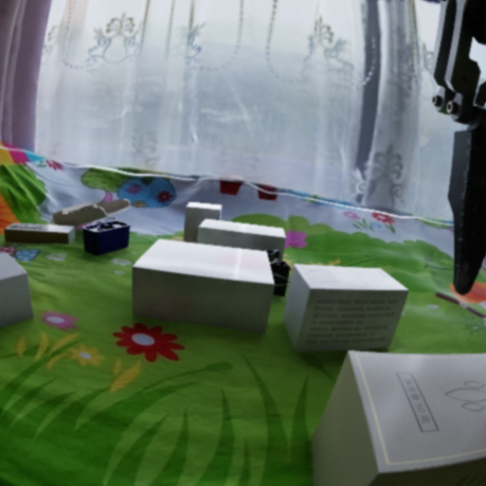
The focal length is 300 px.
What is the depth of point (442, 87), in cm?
9.3
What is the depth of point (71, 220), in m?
0.317
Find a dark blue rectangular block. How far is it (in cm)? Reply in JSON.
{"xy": [103, 237], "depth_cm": 27.6}
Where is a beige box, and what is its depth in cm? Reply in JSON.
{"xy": [417, 447], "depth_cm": 4.5}
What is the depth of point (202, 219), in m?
0.336
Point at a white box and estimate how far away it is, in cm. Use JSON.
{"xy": [162, 292], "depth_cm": 17.6}
